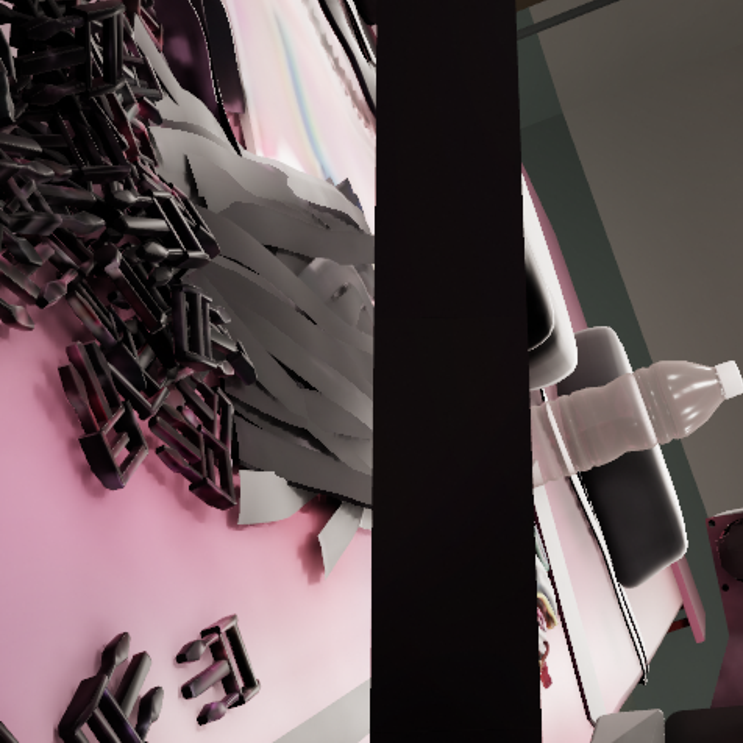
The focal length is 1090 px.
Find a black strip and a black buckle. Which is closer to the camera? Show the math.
Black strip: pixel (430, 358), depth ≈ 11.8 cm
Black buckle: pixel (197, 339), depth ≈ 30.3 cm
Compare the depths: 11.8 < 30.3
Answer: black strip
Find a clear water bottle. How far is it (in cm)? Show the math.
Pixel: (558, 433)
Opposite edges: (609, 382), (633, 450)
Apparent size = √((633 − 609)² + (450 − 382)²) = 72 px
Physical size ≈ 6.3 cm
Distance = focal length × physical size / apparent size = 1090 × 6.3 / 72 = 95.4 cm
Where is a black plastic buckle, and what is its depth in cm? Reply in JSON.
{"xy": [214, 709], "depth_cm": 27.9}
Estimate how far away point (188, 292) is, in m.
0.303
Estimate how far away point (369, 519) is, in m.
0.475
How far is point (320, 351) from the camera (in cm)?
42.1
